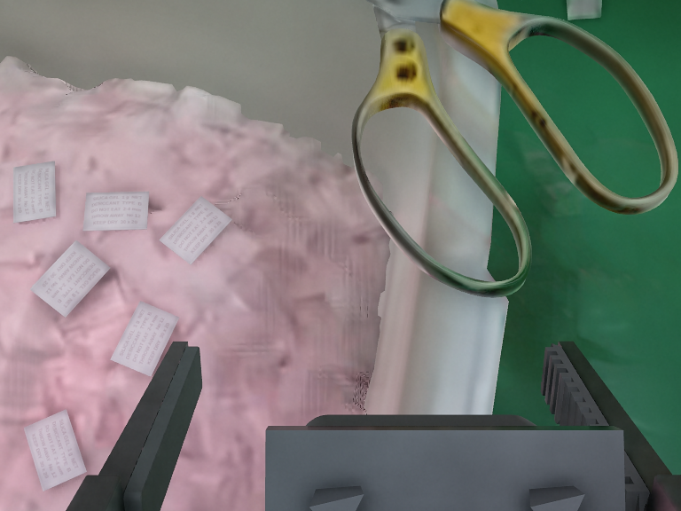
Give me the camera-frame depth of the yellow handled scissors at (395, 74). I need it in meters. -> 0.26 m.
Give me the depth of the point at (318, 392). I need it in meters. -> 0.37 m.
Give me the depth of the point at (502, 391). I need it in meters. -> 0.54 m.
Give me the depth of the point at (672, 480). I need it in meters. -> 0.12 m.
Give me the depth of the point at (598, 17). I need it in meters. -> 0.66 m.
